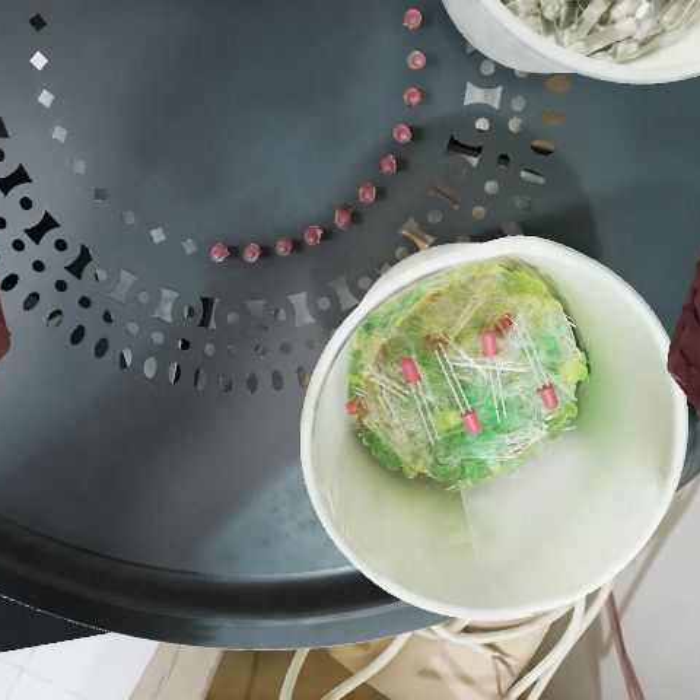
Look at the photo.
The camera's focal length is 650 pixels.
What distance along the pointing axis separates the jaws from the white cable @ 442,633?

0.215m

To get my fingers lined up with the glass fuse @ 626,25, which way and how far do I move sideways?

0.078m to the right

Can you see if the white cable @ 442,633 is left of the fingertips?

no

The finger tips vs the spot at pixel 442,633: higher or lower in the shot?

higher

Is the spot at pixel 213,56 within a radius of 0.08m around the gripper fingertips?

no

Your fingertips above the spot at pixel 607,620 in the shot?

yes

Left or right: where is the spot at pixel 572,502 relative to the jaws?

right

